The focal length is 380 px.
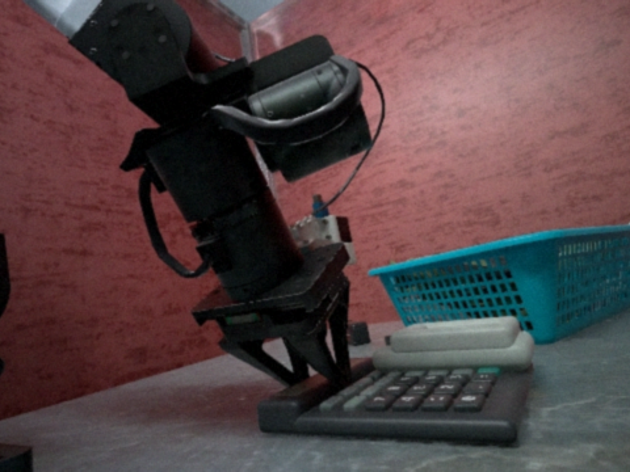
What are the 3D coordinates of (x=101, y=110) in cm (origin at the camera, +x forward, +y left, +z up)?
(75.2, 40.4, 23.9)

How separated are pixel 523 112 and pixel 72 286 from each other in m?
0.89

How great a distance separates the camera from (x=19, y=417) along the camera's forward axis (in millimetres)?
483

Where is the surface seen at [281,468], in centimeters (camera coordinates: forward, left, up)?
(19.4, 1.7, -11.9)

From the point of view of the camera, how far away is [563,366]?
27.6 cm

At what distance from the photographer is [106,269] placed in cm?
69.3

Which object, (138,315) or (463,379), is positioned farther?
(138,315)

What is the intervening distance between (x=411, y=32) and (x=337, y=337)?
0.85 meters

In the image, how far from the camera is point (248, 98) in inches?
8.80

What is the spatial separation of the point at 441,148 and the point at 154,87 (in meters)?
0.74

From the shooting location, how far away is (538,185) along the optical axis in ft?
2.39

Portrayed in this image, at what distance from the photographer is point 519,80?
75.3 centimetres

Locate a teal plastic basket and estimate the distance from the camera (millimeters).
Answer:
(537, 293), 347 millimeters

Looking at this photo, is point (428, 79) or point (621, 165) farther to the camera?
point (428, 79)

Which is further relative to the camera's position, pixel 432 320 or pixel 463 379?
pixel 432 320

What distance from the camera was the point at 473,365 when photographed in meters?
0.25

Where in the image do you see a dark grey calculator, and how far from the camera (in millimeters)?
(431,405), 199 millimeters

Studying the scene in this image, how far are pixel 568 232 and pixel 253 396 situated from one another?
0.34 metres

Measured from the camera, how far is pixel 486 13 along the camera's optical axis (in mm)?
793
